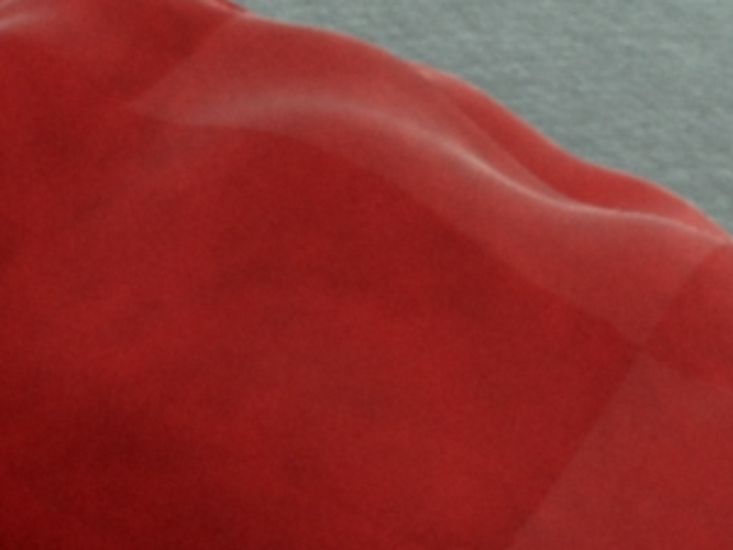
### How far into the scene is the surface at column 59, row 123, counting from the camera?
57.2 centimetres

### How far back from the lens is the surface at column 460, row 468?
53.3 centimetres

### the depth at the surface at column 707, row 257?
59.3 centimetres

### depth from camera for the surface at column 252, row 514
51.6 centimetres

### Depth reading at the surface at column 184, row 55?
60.1 centimetres

